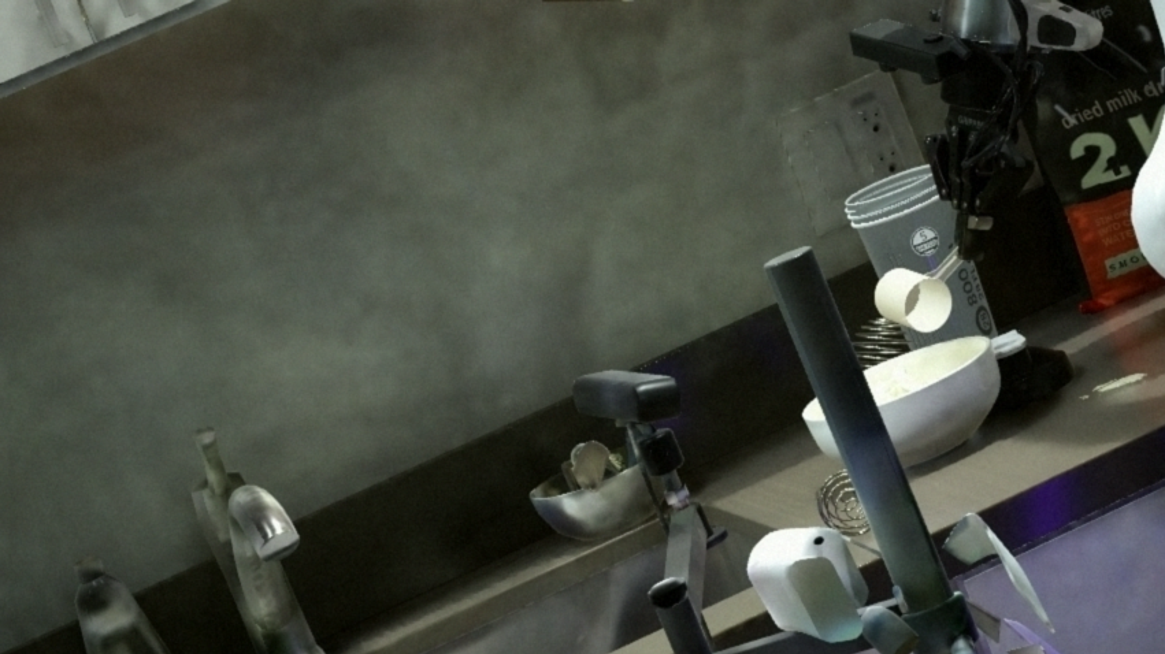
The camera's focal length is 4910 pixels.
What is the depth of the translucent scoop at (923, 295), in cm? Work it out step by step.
Physical span: about 5.0 cm
Edges: (915, 272), (936, 329)
Span in the image = sqrt((936 - 915)^2 + (329 - 272)^2) = 61 px
Depth = focal length * physical span / span in the image = 4910 * 5.0 / 61 = 402.5 cm
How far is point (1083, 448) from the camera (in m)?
3.82
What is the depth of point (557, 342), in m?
4.32
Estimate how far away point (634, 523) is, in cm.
420.6
